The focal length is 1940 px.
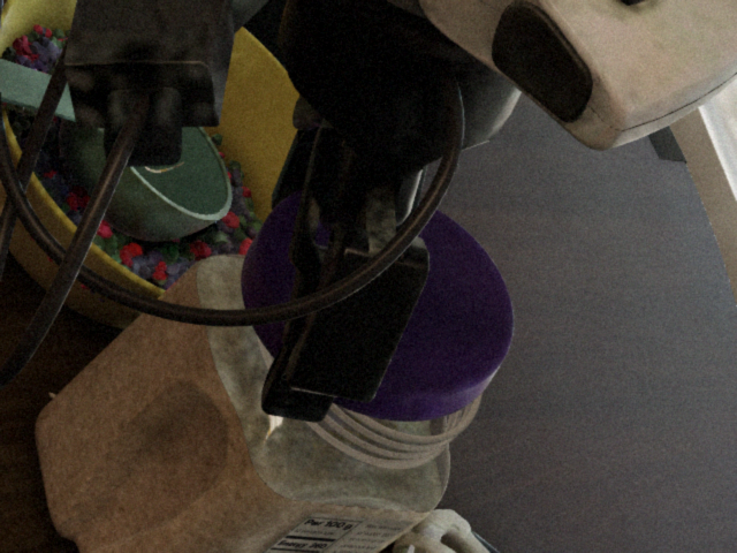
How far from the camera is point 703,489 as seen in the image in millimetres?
1028

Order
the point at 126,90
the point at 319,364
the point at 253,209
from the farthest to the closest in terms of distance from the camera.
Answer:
the point at 253,209 > the point at 319,364 > the point at 126,90

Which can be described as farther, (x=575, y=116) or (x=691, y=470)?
(x=691, y=470)

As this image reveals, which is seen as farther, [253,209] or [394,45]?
[253,209]

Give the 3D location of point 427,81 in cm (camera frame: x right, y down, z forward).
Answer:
(1.7, -5.4, 54.2)

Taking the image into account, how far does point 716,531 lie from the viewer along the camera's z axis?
1.014 meters

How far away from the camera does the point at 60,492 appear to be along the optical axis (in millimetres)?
733

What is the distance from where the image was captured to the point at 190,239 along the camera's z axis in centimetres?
85.0

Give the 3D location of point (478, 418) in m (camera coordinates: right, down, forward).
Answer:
(0.053, 0.069, 0.941)

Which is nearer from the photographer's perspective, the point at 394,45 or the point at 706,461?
the point at 394,45

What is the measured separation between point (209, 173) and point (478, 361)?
0.767 feet

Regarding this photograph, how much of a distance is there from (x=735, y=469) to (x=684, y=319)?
97 mm

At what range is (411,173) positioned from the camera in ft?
1.869

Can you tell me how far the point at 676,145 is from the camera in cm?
121.4

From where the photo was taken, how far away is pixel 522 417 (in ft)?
3.162

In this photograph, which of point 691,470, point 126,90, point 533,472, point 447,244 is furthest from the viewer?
point 691,470

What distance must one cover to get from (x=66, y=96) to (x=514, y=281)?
32.6cm

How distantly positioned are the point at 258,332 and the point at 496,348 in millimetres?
82

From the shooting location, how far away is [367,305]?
560mm

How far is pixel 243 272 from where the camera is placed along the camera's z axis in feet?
2.152

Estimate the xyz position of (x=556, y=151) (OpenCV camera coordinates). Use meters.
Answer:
(0.109, -0.072, 1.122)

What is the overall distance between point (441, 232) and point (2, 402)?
195mm

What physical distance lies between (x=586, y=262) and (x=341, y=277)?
54.1 centimetres
